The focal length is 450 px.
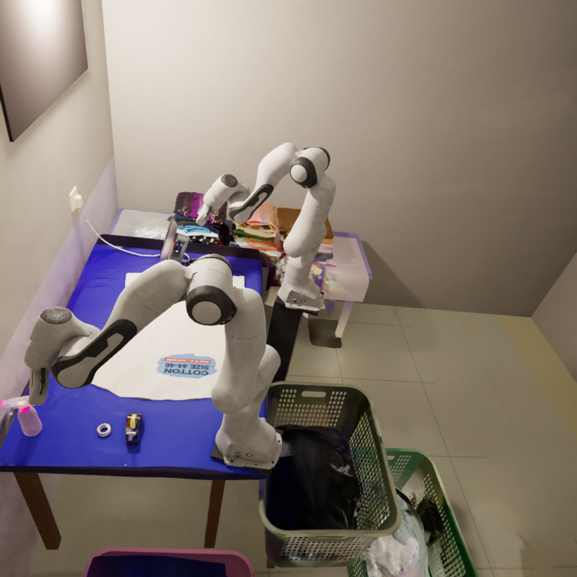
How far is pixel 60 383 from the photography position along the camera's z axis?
3.605 feet

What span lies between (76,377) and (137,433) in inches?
16.41

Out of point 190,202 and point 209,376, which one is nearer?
point 209,376

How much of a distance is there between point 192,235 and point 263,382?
4.178 ft

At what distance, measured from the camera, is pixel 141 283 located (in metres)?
1.061

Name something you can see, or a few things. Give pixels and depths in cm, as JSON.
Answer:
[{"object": "folded patterned garment", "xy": [181, 211], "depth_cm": 237.3}, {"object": "green laundry basket", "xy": [420, 464], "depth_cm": 213.8}, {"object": "black tape dispenser", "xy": [135, 430], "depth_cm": 145.0}, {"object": "grey laundry basket", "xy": [347, 421], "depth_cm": 192.5}, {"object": "grey iron", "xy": [172, 254], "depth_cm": 217.3}]

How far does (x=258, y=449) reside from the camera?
4.642 ft

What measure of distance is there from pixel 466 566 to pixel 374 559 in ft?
1.223

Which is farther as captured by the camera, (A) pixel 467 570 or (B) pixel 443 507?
(B) pixel 443 507

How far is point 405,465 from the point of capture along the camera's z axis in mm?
2175

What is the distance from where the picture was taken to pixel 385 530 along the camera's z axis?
138.2 cm

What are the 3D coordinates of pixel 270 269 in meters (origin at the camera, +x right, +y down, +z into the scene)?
(-0.099, -0.105, 2.483)

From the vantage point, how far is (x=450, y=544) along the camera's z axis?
6.198 ft

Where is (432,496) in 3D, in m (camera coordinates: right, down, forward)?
(0.642, 0.929, 1.989)

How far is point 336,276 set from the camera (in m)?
2.518

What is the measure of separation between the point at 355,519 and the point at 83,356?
4.132ft

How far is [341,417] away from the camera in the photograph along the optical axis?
1.931 m

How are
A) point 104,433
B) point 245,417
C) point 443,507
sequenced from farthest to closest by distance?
1. point 443,507
2. point 104,433
3. point 245,417
